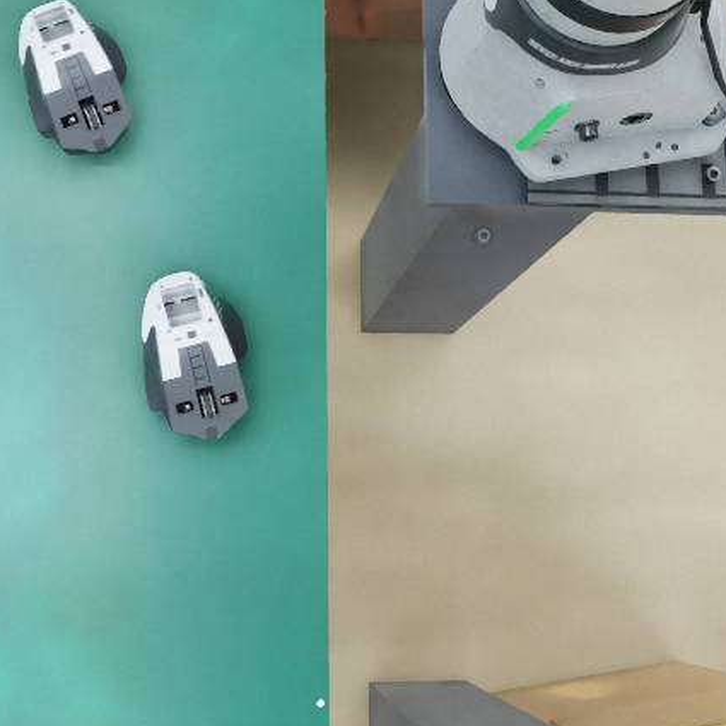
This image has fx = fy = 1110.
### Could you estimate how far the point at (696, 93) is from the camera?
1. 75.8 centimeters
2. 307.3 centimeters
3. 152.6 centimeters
1

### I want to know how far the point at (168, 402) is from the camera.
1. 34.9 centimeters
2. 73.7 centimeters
2

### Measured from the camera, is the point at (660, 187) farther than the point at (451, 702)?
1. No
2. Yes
1

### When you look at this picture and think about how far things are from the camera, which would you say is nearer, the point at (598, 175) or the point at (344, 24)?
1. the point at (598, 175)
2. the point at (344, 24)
1

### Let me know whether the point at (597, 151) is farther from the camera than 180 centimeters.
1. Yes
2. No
2

